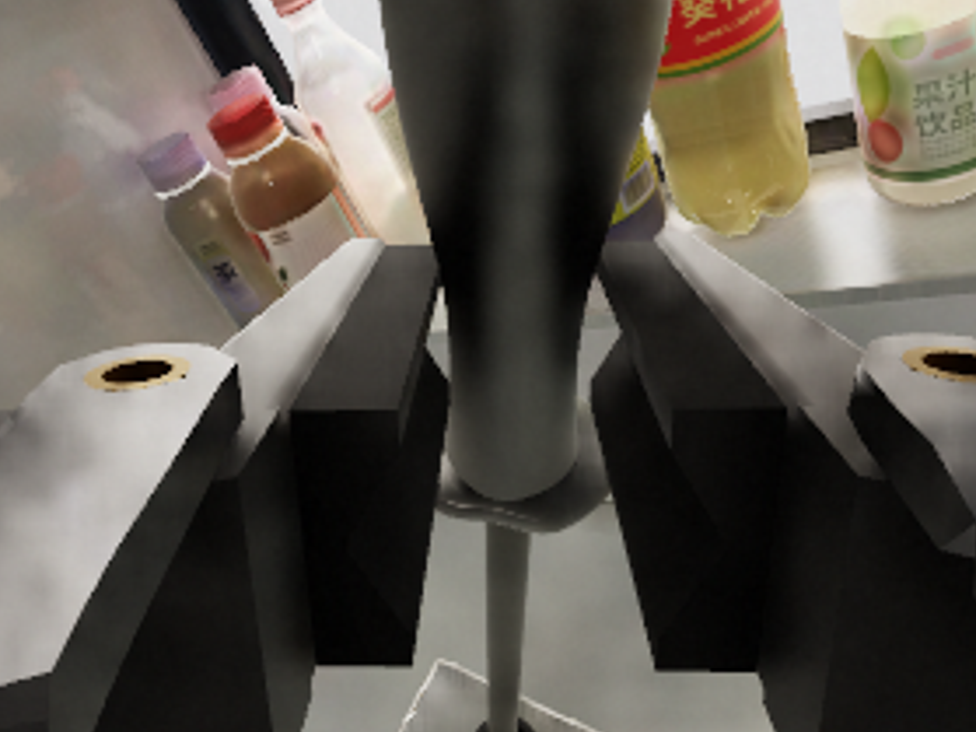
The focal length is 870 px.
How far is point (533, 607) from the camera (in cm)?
55.1
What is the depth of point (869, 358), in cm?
4.9
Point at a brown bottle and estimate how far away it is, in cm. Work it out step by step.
Location: (278, 187)
Edges: (248, 232), (338, 175)
Span in pixels = √((338 - 248)² + (232 - 175)²) = 107 px
Actual span ≈ 6.6 cm
Depth = focal length × actual span / span in pixels = 870 × 6.6 / 107 = 53.7 cm
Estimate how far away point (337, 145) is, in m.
0.561
